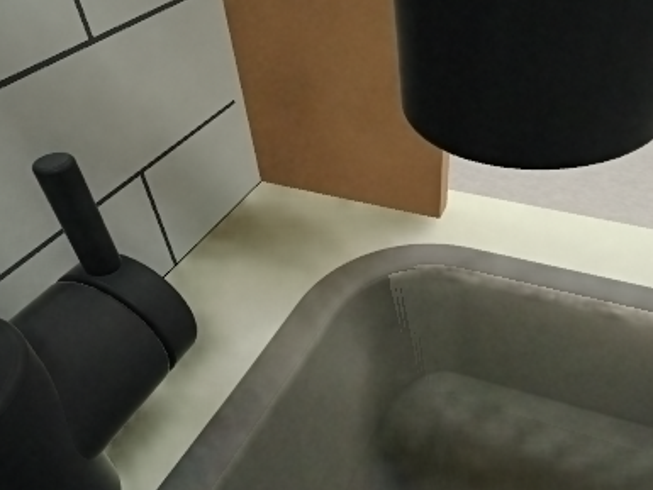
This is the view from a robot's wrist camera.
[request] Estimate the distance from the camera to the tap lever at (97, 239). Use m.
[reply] 0.124 metres
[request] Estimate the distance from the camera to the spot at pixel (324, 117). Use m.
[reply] 0.203 metres
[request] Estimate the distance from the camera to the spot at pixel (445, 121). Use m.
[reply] 0.046 metres
